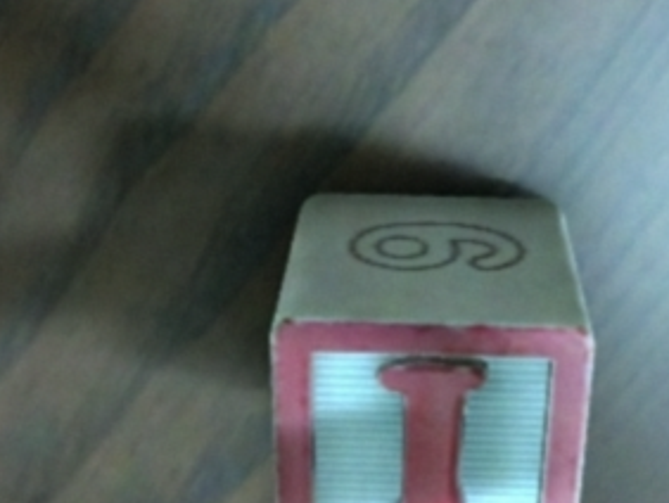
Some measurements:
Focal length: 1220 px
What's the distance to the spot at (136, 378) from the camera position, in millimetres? 152
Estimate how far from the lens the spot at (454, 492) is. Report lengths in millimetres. 119
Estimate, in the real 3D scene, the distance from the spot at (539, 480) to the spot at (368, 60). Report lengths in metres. 0.048
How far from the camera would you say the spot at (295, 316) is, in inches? 4.4
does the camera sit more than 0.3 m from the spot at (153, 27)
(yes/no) no
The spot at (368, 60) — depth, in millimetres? 132
